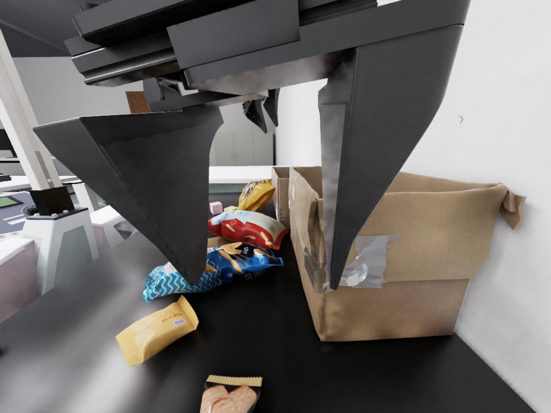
Along the optical axis, what's the offset from the spot at (x=308, y=282) to the yellow snack bag at (x=254, y=191)? Use millimeters. Digits only. -> 297
Along the optical axis, what's the offset from the spot at (x=131, y=196) to the spot at (x=471, y=396)? Use millimeters. Digits only. -> 102
Along the optical axis, what's the offset from the spot at (x=481, y=392) to the spot at (x=107, y=359)? Use millimeters. Digits only. -> 29
Quick one: depth of the small yellow snack packet at (x=138, y=339)? Use millimeters. Digits only. -> 190
Let me know the depth of the spot at (x=476, y=21). Use millimeters. Digits only. -> 198
What depth would a depth sensor at the camera report for the spot at (x=409, y=356)? Use millimeters. Digits only. -> 196
